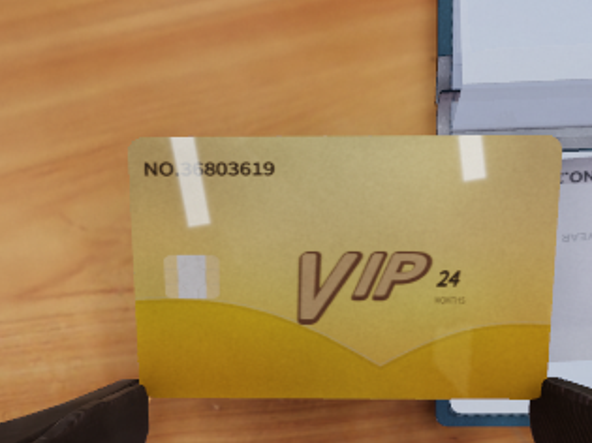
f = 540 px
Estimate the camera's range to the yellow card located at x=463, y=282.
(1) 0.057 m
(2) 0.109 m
2
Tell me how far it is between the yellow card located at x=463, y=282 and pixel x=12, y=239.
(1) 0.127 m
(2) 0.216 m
1
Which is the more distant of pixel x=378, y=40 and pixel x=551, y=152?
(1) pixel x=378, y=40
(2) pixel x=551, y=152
1
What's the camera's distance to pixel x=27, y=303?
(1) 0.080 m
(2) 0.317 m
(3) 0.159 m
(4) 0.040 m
3
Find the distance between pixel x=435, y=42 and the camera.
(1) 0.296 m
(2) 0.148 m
2
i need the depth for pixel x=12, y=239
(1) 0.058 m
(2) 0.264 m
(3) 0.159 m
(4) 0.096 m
3
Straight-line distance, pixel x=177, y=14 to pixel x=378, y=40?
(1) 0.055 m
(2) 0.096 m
1
